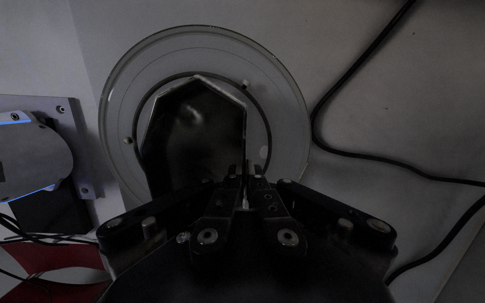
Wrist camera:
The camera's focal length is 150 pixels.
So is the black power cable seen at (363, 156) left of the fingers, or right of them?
right
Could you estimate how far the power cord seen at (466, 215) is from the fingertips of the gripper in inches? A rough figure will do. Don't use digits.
thirteen inches
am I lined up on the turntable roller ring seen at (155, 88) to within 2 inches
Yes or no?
no
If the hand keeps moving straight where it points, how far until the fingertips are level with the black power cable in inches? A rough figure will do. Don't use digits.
two inches
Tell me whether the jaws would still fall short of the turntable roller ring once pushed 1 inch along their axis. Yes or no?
yes
